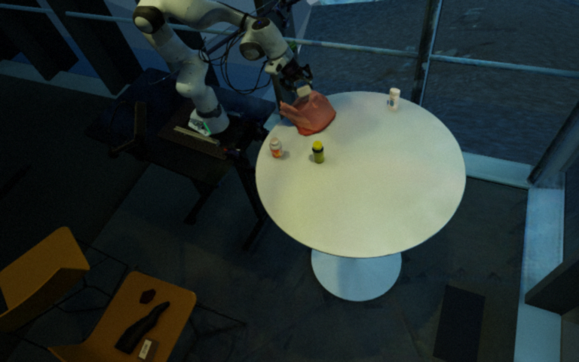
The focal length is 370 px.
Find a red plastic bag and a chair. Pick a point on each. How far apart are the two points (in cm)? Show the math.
Red plastic bag: at (320, 115), depth ≈ 172.8 cm
Chair: at (47, 265), depth ≈ 198.6 cm
Gap across the image ≈ 162.0 cm
Depth gap = 198.6 - 172.8 = 25.8 cm
Distance = √(gap across the image² + depth gap²) = √(162.0² + 25.8²) = 164.0 cm
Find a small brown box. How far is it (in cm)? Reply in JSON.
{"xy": [147, 350], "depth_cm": 163.2}
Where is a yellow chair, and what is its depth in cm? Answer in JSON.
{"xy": [100, 345], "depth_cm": 169.8}
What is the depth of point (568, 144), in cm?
229.5
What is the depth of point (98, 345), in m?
1.70
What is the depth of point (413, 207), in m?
1.49
